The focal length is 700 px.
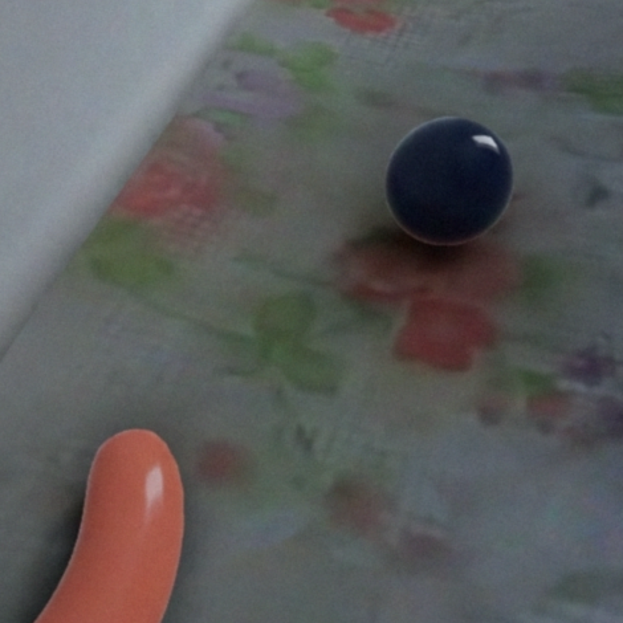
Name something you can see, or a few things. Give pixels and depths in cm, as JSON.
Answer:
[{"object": "dark blue ball", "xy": [456, 161], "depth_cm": 17.4}]

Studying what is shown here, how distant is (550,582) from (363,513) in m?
0.037

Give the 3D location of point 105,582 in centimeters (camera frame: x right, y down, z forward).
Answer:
(-3.5, 4.5, 11.3)

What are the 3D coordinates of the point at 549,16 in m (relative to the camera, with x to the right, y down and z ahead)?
(0.089, -0.112, 0.283)

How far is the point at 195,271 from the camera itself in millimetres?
187

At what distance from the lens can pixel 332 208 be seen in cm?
20.9

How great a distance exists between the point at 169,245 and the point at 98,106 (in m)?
0.065

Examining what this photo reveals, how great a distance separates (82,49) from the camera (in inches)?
8.29

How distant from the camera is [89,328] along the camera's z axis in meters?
0.170

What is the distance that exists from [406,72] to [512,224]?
0.276ft

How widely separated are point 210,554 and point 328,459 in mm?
33

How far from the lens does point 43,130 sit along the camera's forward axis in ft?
0.648

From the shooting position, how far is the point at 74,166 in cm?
21.6

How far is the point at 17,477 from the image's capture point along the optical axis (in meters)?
0.142

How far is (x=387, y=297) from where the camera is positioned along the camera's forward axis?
18.7 centimetres
